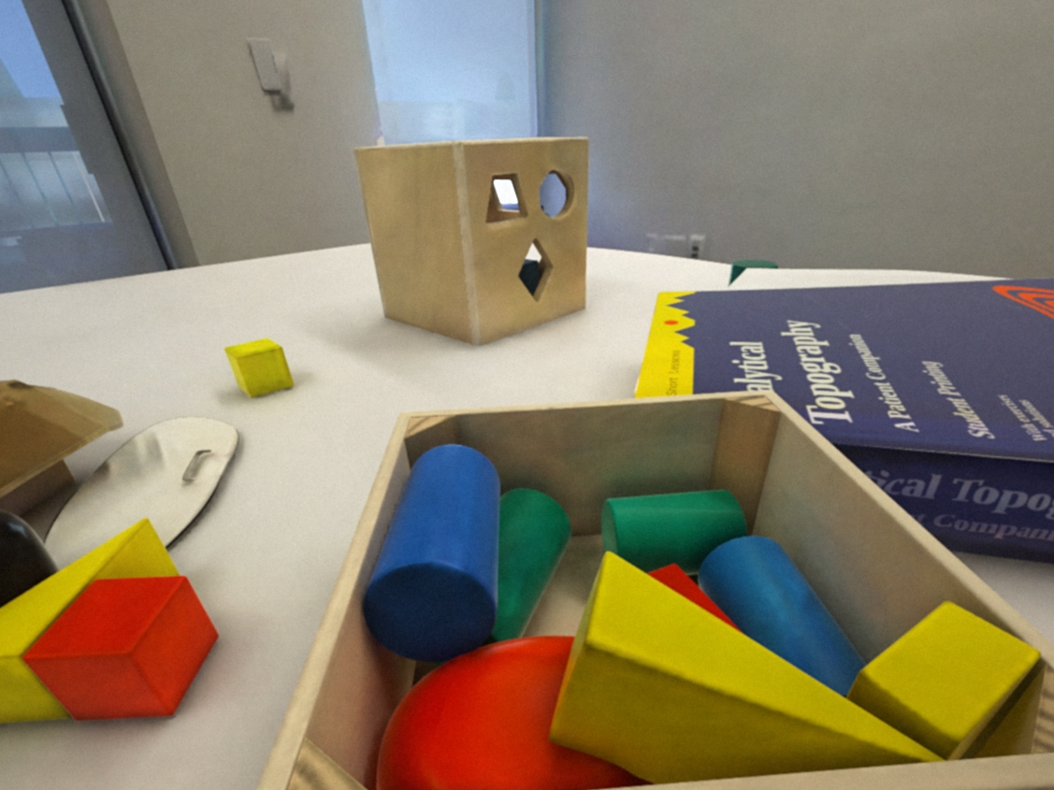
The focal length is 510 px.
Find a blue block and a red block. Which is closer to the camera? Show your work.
Blue block: pixel (452, 511), depth: about 12.4 cm
Red block: pixel (158, 630), depth: about 14.6 cm
Depths: 12.4 < 14.6
Closer to the camera: blue block
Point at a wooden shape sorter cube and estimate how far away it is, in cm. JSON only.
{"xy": [464, 267], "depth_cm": 38.9}
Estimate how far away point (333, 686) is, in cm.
9.3
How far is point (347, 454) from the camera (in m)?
0.28
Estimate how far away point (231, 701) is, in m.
0.15
